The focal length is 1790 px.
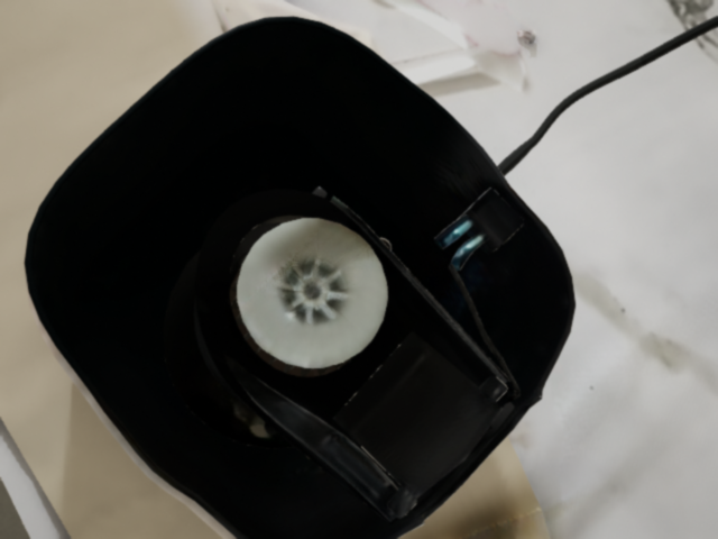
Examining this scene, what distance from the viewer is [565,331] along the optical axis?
0.704 metres

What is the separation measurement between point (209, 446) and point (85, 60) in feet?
0.625

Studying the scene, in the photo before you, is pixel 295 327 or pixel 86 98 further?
pixel 86 98

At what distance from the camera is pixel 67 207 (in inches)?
28.53

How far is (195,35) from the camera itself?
84.8 cm

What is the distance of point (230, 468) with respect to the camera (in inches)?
31.70

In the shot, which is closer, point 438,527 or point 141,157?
point 141,157

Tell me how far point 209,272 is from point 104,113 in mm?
166

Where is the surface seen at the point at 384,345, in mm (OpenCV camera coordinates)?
(10, 30, 697)

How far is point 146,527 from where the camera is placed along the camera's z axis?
2.637 feet

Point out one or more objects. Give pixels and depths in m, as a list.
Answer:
- black cord [581,91]: 0.786 m
- black plastic housing [367,431]: 0.687 m

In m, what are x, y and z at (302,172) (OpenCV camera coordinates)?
(-0.026, -0.045, 0.826)

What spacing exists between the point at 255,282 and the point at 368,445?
77 mm

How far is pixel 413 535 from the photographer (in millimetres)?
820

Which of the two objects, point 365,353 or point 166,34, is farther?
point 166,34

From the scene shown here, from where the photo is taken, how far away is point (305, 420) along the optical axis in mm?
688

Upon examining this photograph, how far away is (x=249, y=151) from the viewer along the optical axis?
82.2 cm

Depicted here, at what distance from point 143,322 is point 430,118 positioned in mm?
178
